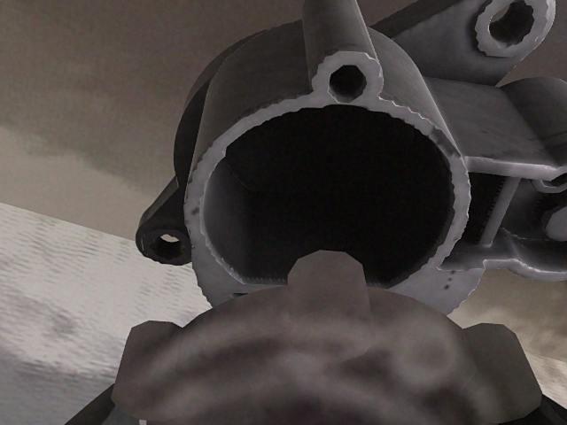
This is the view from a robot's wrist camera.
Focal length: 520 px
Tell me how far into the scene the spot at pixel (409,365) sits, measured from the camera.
0.090 m
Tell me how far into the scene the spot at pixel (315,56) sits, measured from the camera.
0.120 m
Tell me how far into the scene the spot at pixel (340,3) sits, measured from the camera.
0.137 m
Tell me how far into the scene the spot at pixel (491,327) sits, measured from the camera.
0.099 m
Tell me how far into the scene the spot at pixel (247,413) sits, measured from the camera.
0.091 m
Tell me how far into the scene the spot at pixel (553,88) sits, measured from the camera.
0.168 m
